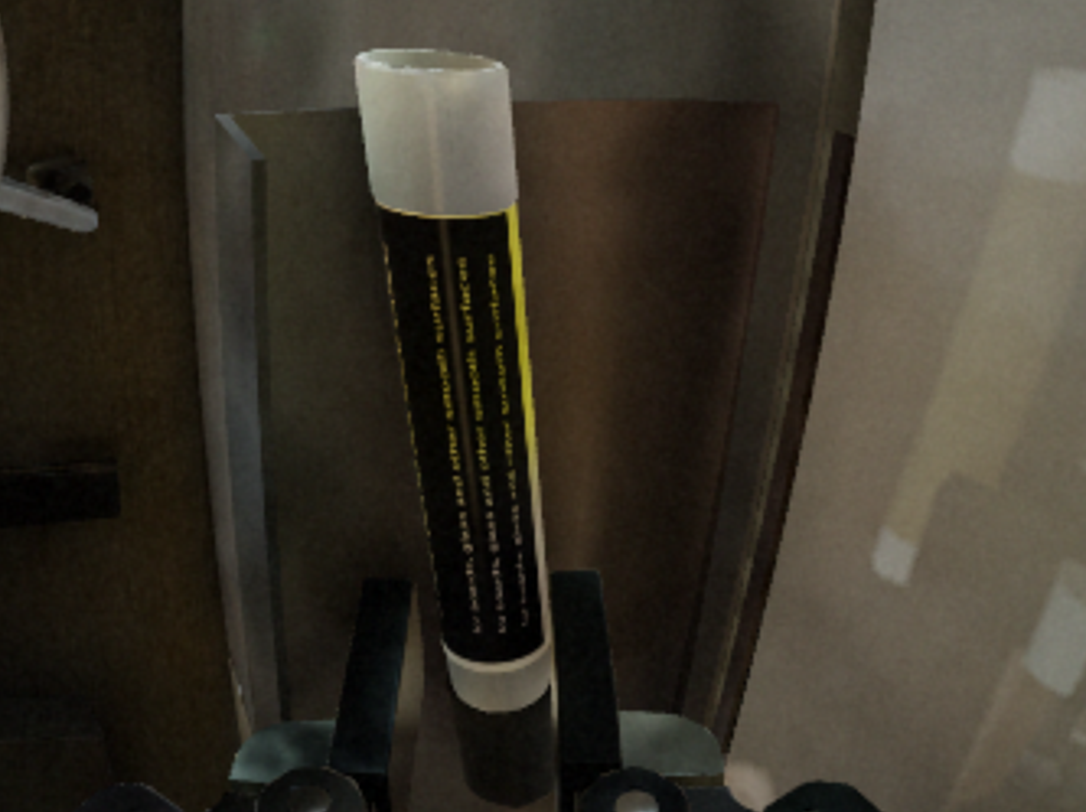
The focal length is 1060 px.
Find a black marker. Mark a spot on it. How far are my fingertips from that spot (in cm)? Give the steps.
Where the fingertips would meet: pixel (483, 627), depth ~ 14.8 cm
Black marker: pixel (464, 422), depth ~ 12.5 cm
Ahead = object depth - fingertip depth = 12.5 - 14.8 = -2.3 cm
Right of the fingertips ~ -0.1 cm
Down from the fingertips ~ -3.2 cm
Straight-line distance = sqrt(ahead**2 + right**2 + down**2) = sqrt((-2.3)**2 + (-0.1)**2 + (-3.2)**2) = 3.9 cm
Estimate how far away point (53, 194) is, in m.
0.888
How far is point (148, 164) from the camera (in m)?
0.974
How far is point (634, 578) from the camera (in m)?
0.173
